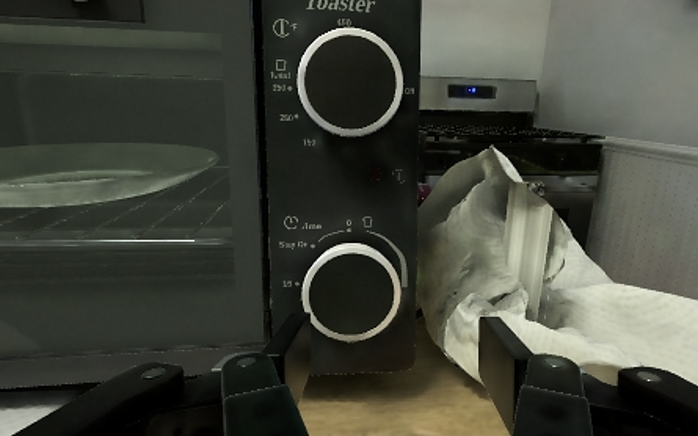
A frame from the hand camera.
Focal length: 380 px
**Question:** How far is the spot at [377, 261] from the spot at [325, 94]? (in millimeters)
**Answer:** Around 72 mm.

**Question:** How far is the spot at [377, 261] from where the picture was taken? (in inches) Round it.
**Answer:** Around 6 in.

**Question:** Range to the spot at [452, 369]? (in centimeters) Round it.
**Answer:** Around 22 cm.

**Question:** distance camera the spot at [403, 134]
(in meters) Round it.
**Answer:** Around 0.17 m.

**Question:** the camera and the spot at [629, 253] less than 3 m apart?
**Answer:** Yes.

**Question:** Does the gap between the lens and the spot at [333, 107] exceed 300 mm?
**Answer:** No.

